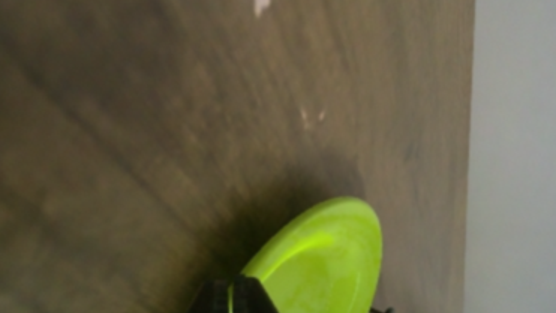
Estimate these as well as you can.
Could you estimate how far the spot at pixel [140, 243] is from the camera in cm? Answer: about 11.6cm
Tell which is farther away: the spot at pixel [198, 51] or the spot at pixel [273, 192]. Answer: the spot at pixel [273, 192]
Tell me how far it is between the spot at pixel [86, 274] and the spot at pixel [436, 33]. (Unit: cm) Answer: about 22.7cm
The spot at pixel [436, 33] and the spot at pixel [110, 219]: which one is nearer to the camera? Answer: the spot at pixel [110, 219]
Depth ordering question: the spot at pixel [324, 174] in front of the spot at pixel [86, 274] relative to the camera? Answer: no
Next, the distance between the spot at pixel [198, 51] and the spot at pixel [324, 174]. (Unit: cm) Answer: about 9.9cm
